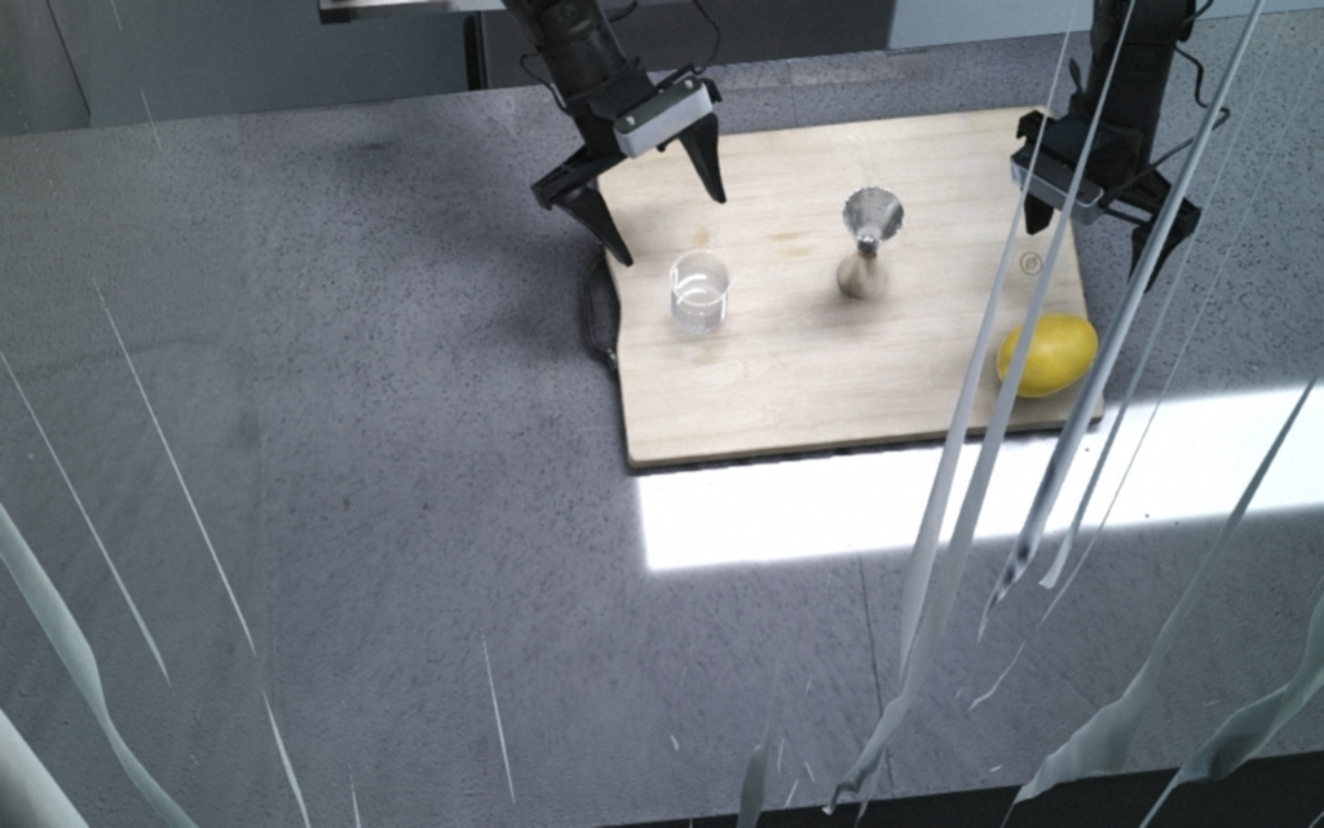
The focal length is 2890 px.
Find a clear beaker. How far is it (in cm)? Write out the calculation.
Pixel: (706, 271)
Endpoints: (669, 282), (726, 300)
Size in the image = √((726 − 669)² + (300 − 282)²) = 60 px
Physical size ≈ 4.6 cm
Distance = focal length × physical size / size in the image = 2890 × 4.6 / 60 = 221.6 cm
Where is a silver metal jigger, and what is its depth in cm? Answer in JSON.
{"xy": [865, 268], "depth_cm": 226.5}
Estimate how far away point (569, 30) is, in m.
2.125
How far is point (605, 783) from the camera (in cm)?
217.0
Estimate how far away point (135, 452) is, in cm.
226.4
